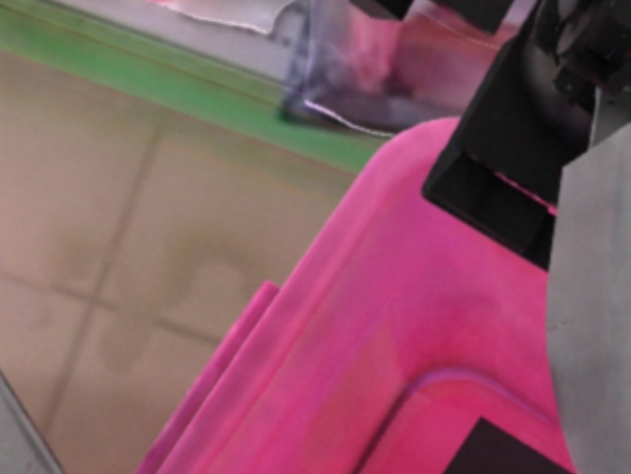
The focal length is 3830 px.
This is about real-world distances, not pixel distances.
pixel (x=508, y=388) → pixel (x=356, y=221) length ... 1 foot.
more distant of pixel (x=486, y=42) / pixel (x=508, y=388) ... Pixel (x=486, y=42).
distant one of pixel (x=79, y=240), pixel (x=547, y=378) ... Pixel (x=79, y=240).
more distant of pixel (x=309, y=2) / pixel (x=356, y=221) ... Pixel (x=309, y=2).
